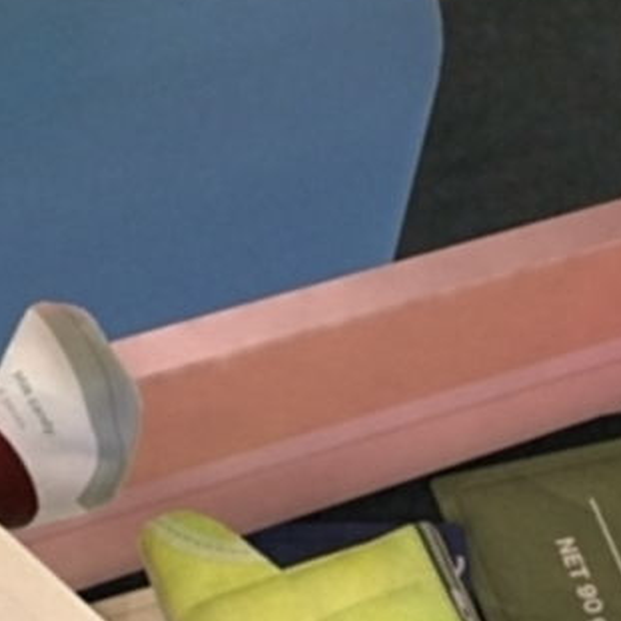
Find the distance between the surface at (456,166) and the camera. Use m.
approx. 1.210m
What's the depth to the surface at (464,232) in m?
approx. 1.188m
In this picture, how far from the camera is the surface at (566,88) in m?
approx. 1.247m
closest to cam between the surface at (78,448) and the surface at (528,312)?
the surface at (78,448)
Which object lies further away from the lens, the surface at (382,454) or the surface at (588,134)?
the surface at (588,134)
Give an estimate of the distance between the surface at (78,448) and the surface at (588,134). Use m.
approx. 0.746m
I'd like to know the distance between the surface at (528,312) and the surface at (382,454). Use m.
approx. 0.049m
